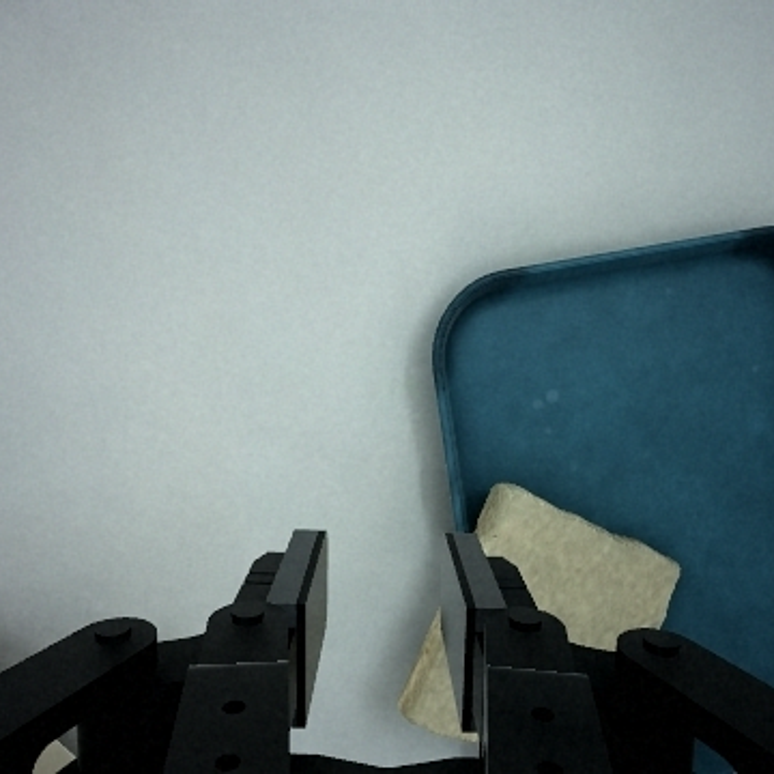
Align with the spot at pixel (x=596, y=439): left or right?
Right, no doubt.
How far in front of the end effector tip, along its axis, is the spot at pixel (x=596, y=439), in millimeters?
154 millimeters in the pointing direction.
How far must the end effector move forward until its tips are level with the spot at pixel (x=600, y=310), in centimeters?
About 15.5 centimeters.
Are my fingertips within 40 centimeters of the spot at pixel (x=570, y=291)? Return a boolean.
True
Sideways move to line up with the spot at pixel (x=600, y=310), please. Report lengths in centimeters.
Close to 8.7 centimeters to the right.
